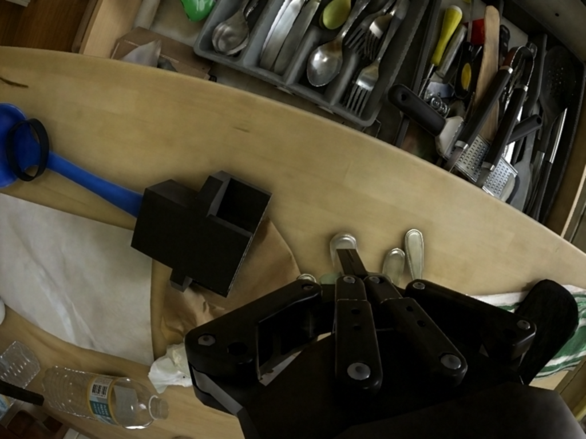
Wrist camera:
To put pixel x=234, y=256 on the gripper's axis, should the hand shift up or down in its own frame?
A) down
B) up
A
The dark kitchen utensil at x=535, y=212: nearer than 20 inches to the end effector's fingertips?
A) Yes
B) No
A
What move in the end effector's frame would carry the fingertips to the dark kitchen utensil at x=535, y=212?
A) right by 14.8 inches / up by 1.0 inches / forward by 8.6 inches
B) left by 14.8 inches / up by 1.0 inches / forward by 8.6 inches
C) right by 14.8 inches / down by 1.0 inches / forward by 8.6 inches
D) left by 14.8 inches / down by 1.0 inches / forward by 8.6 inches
C
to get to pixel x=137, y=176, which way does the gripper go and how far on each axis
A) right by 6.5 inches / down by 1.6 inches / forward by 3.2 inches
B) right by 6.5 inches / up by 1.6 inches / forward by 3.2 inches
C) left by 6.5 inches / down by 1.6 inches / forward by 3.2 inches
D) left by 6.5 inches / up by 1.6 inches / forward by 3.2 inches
D
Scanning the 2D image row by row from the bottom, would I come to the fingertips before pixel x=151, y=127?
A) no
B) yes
B
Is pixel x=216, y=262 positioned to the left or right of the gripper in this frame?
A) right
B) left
B
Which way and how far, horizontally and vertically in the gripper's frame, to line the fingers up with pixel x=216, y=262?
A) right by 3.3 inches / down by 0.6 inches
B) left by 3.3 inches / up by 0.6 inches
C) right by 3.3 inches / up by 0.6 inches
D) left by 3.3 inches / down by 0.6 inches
D
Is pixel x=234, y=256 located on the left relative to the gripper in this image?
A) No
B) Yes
B
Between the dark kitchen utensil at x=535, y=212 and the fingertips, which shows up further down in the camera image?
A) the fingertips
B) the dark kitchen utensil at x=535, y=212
A
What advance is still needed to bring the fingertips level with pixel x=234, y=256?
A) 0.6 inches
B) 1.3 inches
B
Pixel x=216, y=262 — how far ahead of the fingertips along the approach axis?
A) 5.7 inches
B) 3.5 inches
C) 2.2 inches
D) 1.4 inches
D
